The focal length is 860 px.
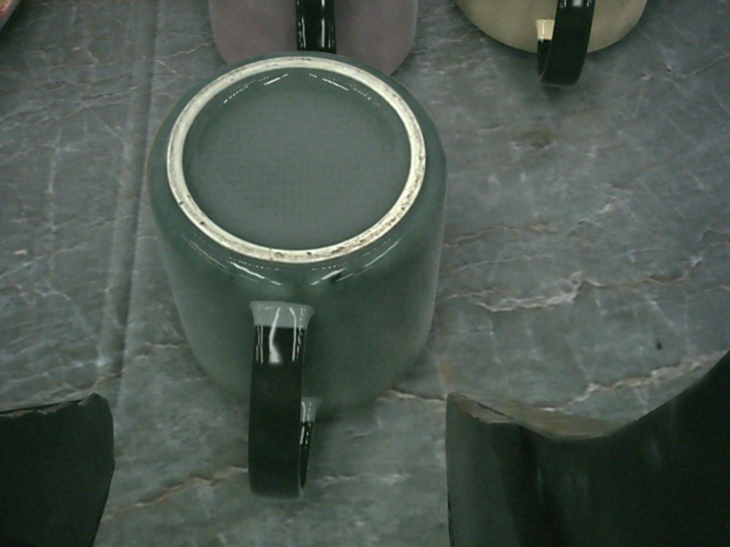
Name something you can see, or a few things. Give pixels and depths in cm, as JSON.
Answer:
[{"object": "dark grey green mug", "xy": [291, 177], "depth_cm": 23.6}]

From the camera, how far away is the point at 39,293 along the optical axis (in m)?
0.312

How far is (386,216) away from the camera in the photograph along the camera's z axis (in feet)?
0.740

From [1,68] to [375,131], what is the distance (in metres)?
0.203

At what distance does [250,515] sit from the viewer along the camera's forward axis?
27.5 centimetres

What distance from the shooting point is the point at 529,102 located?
0.361m

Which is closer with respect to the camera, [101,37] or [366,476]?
[366,476]

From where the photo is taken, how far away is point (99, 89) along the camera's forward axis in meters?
0.359

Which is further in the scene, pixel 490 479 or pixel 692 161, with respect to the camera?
pixel 692 161

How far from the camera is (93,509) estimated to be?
0.399 ft

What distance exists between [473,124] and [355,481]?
0.157 meters

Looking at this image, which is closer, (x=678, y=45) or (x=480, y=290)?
(x=480, y=290)

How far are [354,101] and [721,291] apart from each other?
0.534 feet

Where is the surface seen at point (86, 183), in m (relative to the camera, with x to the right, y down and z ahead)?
(-0.109, -0.035, 0.336)

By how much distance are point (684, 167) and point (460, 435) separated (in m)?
0.278

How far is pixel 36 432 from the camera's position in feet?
0.325

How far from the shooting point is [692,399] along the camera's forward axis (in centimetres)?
4.0

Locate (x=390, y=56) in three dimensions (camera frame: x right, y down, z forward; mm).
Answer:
(10, -90, 355)
